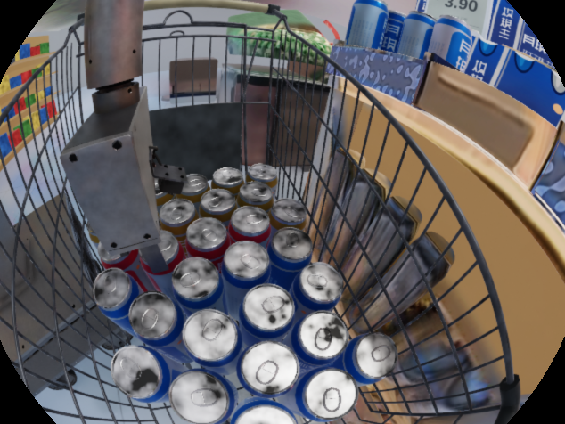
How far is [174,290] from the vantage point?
0.209 m

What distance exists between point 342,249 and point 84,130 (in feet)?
1.247

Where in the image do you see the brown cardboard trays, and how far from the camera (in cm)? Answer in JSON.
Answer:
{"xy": [446, 93], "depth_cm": 14.7}

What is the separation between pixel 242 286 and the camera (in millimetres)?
237

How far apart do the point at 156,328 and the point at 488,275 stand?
0.303m

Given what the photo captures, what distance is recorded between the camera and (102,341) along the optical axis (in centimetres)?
33.8

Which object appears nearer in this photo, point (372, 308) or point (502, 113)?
point (502, 113)

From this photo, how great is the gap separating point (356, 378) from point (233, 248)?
0.213 metres

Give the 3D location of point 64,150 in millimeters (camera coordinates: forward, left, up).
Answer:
(65, 113, 32)

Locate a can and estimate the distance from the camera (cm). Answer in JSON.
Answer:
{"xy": [266, 374], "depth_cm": 15.6}

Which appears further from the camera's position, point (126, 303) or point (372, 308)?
point (372, 308)

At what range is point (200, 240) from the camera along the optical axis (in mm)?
261

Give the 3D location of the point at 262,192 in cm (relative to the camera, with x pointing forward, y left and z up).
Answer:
(35.5, 3.4, 3.2)

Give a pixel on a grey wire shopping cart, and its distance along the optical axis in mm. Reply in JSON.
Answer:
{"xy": [184, 146], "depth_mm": 366}

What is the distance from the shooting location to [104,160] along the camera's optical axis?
80 mm

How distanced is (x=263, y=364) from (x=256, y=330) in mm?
39

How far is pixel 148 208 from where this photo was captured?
11.3 centimetres

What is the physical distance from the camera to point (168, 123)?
0.331 meters

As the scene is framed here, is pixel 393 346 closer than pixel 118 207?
No

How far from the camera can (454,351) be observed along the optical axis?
0.124 meters
